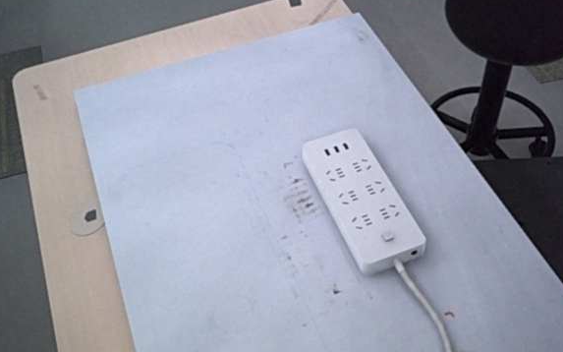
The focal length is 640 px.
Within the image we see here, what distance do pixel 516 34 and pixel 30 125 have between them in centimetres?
91.5

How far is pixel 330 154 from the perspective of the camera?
88.4 cm

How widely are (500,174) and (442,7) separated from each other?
3.709 ft

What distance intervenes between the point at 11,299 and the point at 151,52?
809 millimetres

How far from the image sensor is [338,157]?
87.9 centimetres

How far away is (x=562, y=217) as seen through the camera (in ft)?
3.752

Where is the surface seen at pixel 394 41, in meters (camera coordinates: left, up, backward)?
(-0.369, 0.438, -2.079)

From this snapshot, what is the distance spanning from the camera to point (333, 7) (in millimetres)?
1162

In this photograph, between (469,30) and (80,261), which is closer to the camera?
(80,261)

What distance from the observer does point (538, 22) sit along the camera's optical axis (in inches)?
50.11

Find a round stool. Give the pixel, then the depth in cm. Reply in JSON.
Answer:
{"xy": [548, 24], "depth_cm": 126.8}

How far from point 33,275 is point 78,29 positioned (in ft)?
3.181

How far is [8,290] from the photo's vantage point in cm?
158.1

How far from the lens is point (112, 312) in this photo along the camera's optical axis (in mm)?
802

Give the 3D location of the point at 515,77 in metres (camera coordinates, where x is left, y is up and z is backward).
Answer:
(-0.716, 0.302, -1.944)

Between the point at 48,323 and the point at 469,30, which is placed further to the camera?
the point at 48,323

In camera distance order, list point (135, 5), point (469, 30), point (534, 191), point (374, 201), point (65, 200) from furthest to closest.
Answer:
point (135, 5), point (469, 30), point (534, 191), point (65, 200), point (374, 201)

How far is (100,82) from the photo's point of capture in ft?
3.513

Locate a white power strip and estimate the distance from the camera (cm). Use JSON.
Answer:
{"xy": [331, 162], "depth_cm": 87.4}
